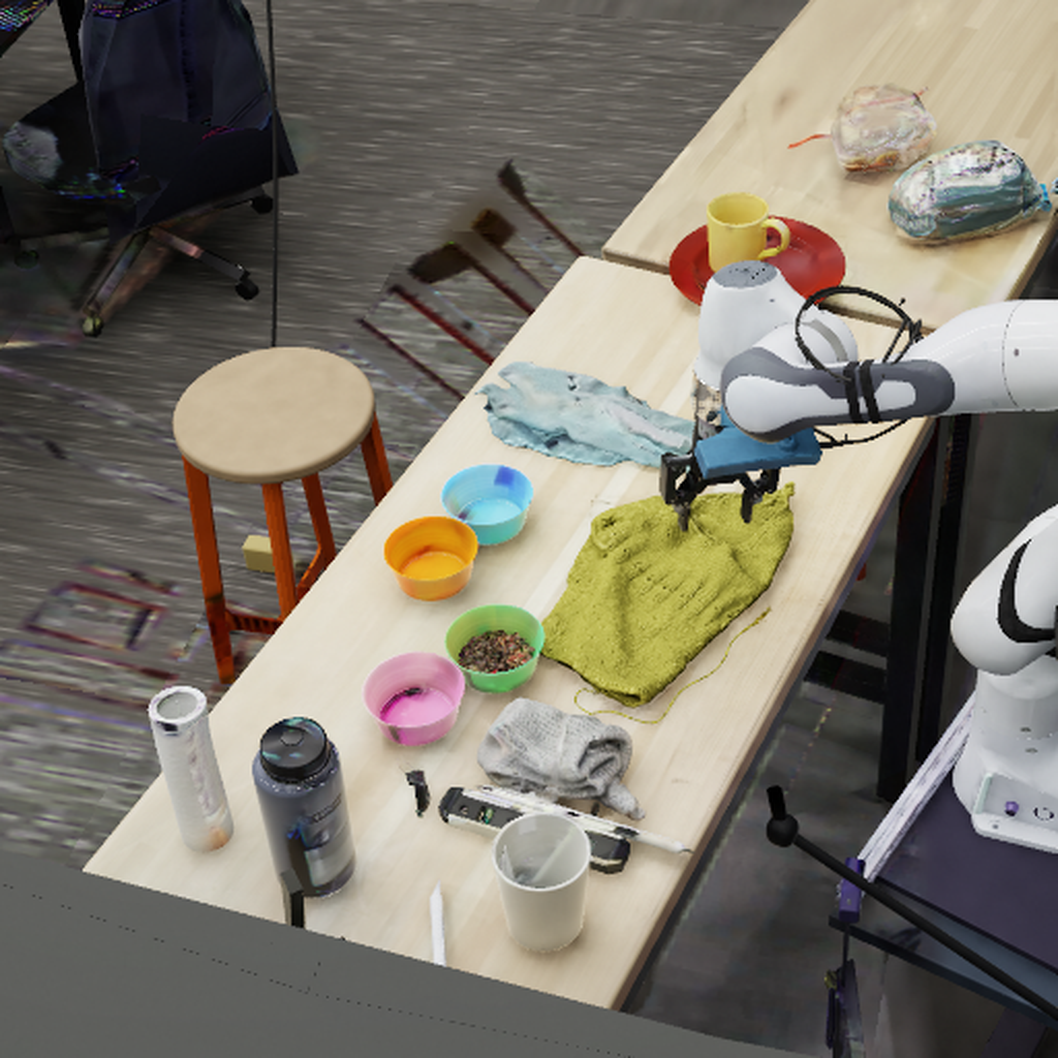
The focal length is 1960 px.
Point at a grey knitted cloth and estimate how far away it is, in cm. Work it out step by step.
Position in the image: (530, 759)
Opposite edges: (486, 736), (623, 773)
Apparent size = √((623 − 486)² + (773 − 736)²) = 142 px
Physical size ≈ 15.9 cm
Distance = focal length × physical size / apparent size = 1960 × 15.9 / 142 = 219.5 cm
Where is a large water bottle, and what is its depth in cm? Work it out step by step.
Position in the image: (313, 827)
Opposite edges: (264, 828), (349, 813)
Apparent size = √((349 − 264)² + (828 − 813)²) = 86 px
Physical size ≈ 8.9 cm
Distance = focal length × physical size / apparent size = 1960 × 8.9 / 86 = 202.8 cm
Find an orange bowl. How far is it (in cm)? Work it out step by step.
Position in the image: (424, 565)
Opposite edges: (384, 558), (474, 558)
Apparent size = 474 − 384 = 90 px
Physical size ≈ 11.4 cm
Distance = focal length × physical size / apparent size = 1960 × 11.4 / 90 = 248.3 cm
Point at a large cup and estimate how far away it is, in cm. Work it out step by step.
Position in the image: (532, 873)
Opposite edges: (541, 812), (541, 952)
Apparent size = 952 − 812 = 140 px
Physical size ≈ 14.5 cm
Distance = focal length × physical size / apparent size = 1960 × 14.5 / 140 = 203.0 cm
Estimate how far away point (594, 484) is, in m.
2.580
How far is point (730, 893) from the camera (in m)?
3.241
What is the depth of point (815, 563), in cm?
244.3
